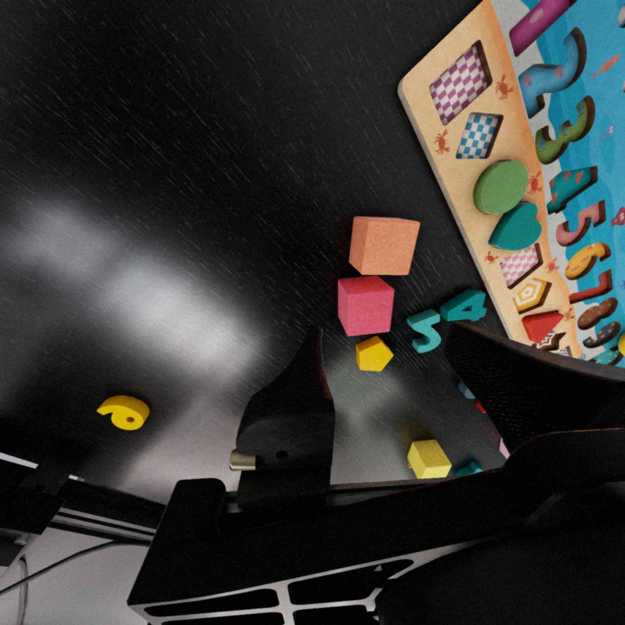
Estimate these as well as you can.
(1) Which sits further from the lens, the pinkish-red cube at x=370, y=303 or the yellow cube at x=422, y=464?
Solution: The yellow cube
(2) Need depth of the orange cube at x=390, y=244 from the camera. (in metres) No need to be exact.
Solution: 0.15 m
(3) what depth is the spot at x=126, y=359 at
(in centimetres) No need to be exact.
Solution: 20 cm
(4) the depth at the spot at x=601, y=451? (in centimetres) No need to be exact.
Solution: 3 cm
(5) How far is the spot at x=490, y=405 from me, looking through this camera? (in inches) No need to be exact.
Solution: 4 in
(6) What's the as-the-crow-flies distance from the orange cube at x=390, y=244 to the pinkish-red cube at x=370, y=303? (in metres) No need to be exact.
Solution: 0.04 m
